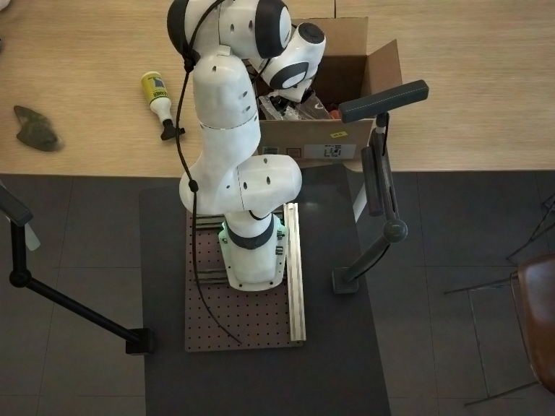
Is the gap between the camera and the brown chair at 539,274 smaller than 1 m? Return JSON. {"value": false}
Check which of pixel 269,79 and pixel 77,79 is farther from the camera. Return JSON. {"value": "pixel 77,79"}
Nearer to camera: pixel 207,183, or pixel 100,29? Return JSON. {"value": "pixel 207,183"}
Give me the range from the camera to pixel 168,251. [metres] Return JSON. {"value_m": 1.48}
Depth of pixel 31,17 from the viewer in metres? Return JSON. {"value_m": 1.95}
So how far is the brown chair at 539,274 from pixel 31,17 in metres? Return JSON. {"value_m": 2.01}
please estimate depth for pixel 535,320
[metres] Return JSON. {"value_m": 1.75}
